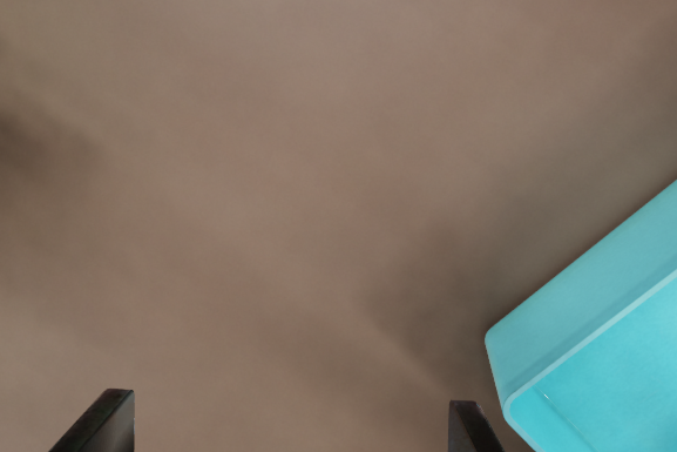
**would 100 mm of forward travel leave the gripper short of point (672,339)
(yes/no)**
Yes.

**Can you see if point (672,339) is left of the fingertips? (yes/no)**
No.

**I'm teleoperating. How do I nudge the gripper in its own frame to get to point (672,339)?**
It's 286 mm right, 76 mm down and 266 mm forward.

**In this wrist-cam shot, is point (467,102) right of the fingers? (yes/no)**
Yes.

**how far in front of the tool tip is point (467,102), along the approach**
258 mm or so.

